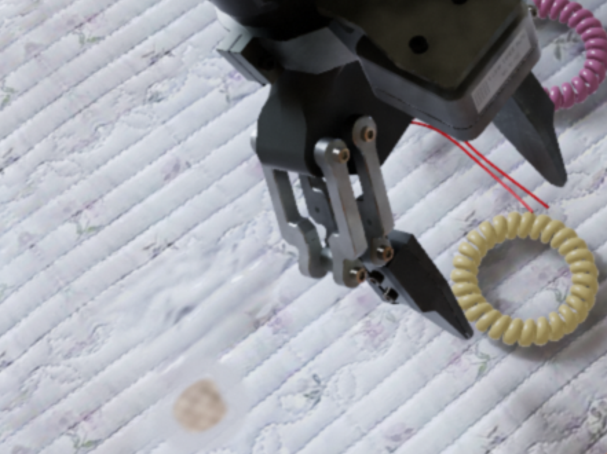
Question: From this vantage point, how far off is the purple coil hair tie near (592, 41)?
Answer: About 726 mm

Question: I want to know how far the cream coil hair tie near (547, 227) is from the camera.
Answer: About 692 mm

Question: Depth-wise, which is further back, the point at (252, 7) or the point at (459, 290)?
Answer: The point at (459, 290)

